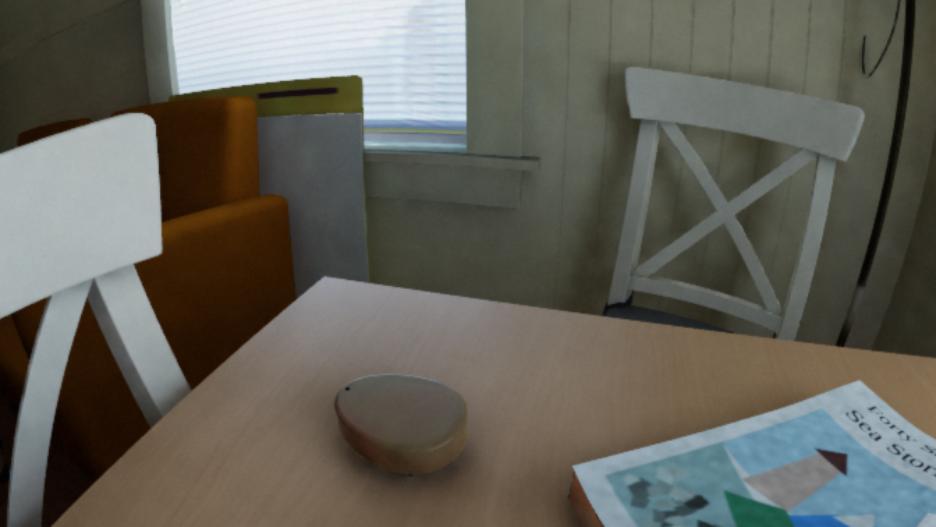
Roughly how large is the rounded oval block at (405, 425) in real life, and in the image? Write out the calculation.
Actual size ≈ 6.2 cm
Edge pixels: (338, 425), (467, 425)
Size in pixels = 467 − 338 = 129 px
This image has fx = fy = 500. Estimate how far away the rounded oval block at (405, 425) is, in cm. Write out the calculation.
Distance from the camera = focal length × actual size / size in pixels = 500 × 6.2 / 129 = 24.0 cm
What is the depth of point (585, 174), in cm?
97.0
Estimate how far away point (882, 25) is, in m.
0.64
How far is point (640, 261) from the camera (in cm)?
101.5
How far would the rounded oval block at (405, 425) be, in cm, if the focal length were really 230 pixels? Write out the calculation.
Distance from the camera = focal length × actual size / size in pixels = 230 × 6.2 / 129 = 11.1 cm
